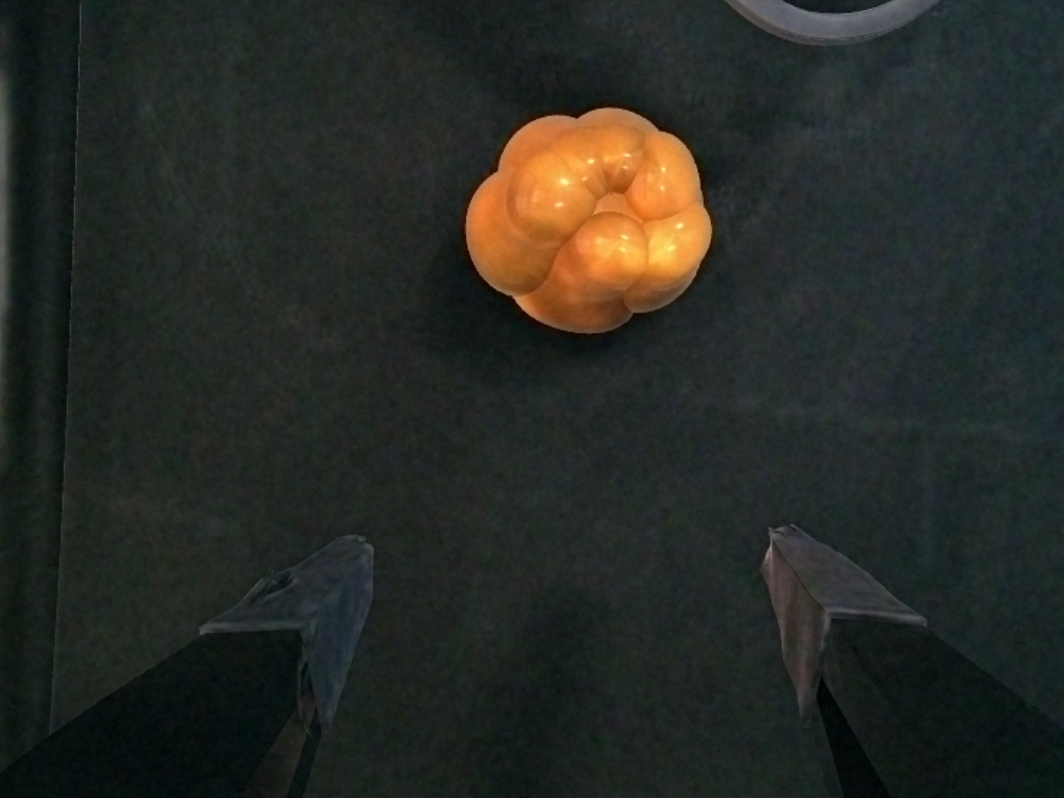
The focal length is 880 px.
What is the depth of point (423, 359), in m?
0.22
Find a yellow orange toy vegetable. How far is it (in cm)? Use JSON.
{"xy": [573, 194], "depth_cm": 15.0}
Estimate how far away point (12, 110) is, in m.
0.20
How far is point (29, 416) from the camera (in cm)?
22.0
